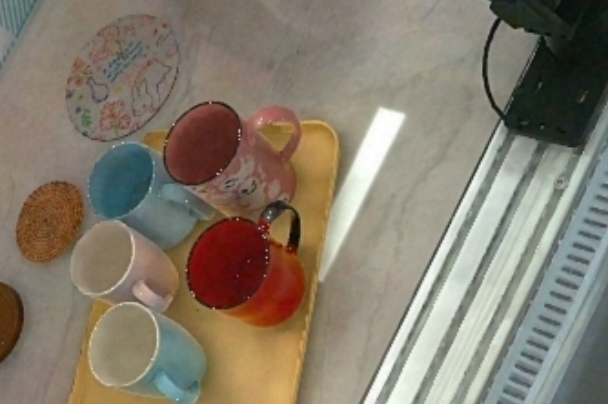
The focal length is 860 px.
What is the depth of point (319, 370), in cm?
81.0
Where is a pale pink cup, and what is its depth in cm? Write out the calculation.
Position in the image: (108, 270)
Endpoints: (76, 244), (176, 294)
Size in pixels = sqrt((176 - 76)^2 + (294 - 244)^2) = 112 px
Actual size: about 11.6 cm
Depth = focal length * actual size / size in pixels = 860 * 11.6 / 112 = 89.1 cm
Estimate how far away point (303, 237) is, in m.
0.860
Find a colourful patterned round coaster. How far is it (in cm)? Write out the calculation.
Position in the image: (137, 88)
Endpoints: (74, 125), (170, 29)
Size in pixels = sqrt((170 - 74)^2 + (125 - 29)^2) = 136 px
Actual size: about 17.3 cm
Depth = focal length * actual size / size in pixels = 860 * 17.3 / 136 = 109.4 cm
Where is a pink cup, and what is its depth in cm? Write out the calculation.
Position in the image: (213, 144)
Endpoints: (162, 153), (294, 167)
Size in pixels = sqrt((294 - 162)^2 + (167 - 153)^2) = 133 px
Actual size: about 13.9 cm
Depth = focal length * actual size / size in pixels = 860 * 13.9 / 133 = 89.9 cm
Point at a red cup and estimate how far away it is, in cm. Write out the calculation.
Position in the image: (239, 261)
Endpoints: (185, 272), (300, 261)
Size in pixels = sqrt((300 - 185)^2 + (272 - 261)^2) = 116 px
Actual size: about 11.0 cm
Depth = focal length * actual size / size in pixels = 860 * 11.0 / 116 = 81.6 cm
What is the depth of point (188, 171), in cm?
86.9
